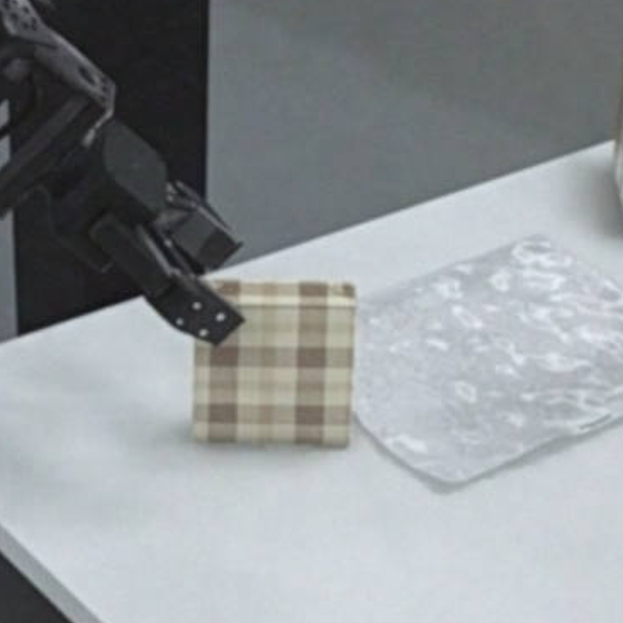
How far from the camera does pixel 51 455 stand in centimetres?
123.3

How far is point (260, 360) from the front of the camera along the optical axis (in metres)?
1.220

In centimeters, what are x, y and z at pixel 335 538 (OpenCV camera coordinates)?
(1.4, 13.5, 117.2)

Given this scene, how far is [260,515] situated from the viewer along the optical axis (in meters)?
1.189

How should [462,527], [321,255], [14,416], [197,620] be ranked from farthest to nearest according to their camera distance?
[321,255] → [14,416] → [462,527] → [197,620]

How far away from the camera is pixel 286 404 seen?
1237mm

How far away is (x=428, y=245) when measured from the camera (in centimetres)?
149.5

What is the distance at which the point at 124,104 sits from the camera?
6.416 ft

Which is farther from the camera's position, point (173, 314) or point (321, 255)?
point (321, 255)

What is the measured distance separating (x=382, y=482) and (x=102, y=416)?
7.46 inches

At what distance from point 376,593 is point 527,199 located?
1.718 feet

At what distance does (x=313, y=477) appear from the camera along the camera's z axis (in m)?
1.225

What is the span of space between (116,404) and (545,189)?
1.519 feet

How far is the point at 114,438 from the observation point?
125.2cm

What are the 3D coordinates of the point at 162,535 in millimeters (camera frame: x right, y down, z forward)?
(-88, 132, 1167)

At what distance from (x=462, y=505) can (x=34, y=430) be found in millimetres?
276

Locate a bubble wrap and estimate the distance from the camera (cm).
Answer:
(498, 318), 139.7 cm

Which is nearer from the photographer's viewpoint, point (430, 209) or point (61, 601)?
point (61, 601)
